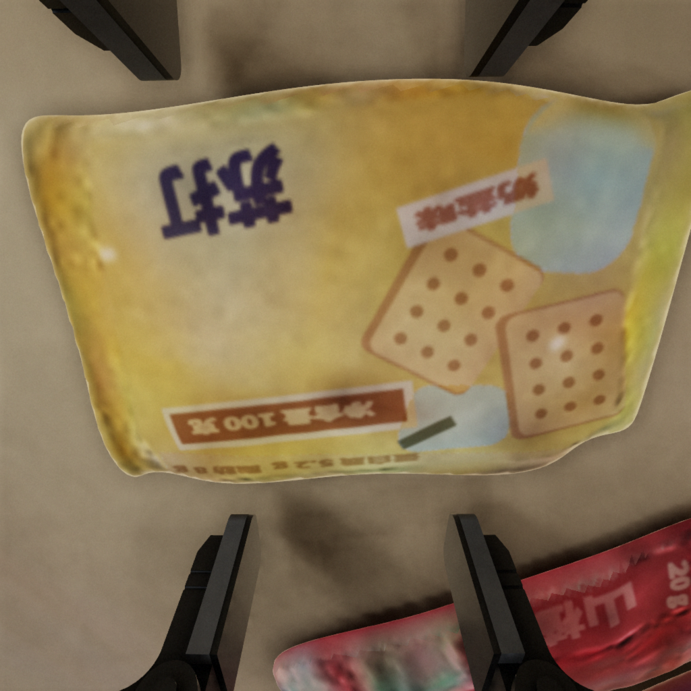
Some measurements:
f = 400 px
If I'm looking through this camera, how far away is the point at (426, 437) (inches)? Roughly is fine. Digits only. 4
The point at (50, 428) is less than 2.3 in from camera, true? No
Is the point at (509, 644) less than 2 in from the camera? No
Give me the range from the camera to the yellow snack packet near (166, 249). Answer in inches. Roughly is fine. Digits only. 3
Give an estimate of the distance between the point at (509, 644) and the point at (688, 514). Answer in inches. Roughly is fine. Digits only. 4
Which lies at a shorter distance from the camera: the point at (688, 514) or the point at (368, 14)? point at (368, 14)
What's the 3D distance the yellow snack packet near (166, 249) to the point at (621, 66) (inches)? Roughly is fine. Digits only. 4
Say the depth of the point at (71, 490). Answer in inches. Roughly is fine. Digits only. 5
